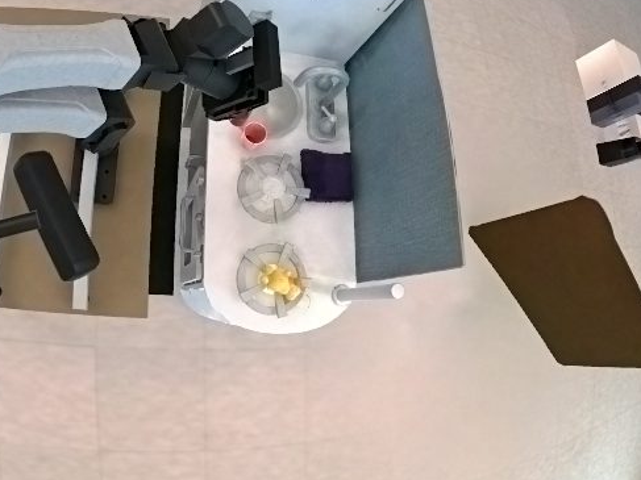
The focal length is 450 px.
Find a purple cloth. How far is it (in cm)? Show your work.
Position in the image: (323, 167)
Endpoints: (327, 152), (327, 203)
Apparent size = 203 - 152 = 51 px
Physical size ≈ 10.3 cm
Depth = focal length × physical size / apparent size = 450 × 10.3 / 51 = 90.9 cm
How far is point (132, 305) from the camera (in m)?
0.629
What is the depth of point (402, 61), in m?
0.746
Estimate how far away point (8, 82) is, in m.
0.343
